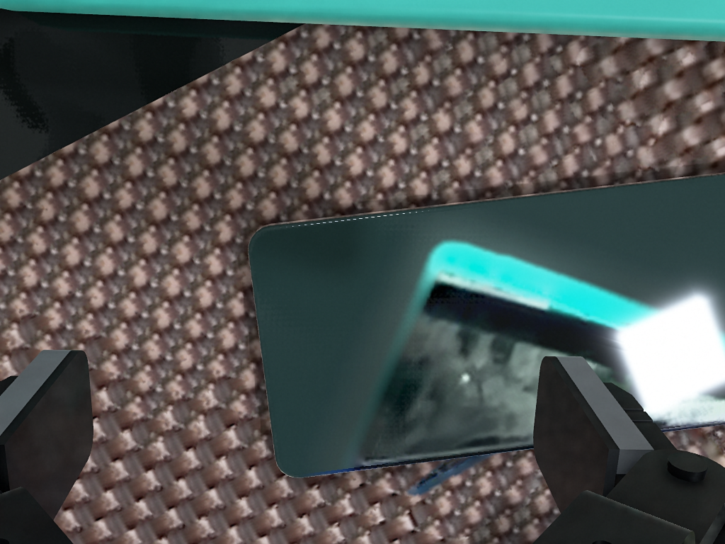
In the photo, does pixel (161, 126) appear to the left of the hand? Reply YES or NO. YES
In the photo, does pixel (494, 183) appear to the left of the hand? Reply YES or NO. NO
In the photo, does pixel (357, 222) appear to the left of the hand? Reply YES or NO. NO
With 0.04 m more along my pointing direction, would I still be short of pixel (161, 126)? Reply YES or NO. YES
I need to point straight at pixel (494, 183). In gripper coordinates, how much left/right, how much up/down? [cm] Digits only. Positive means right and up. [5.0, 2.5]
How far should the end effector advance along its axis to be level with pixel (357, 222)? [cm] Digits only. 7.0
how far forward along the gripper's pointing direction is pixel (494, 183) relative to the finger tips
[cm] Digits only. 8.1
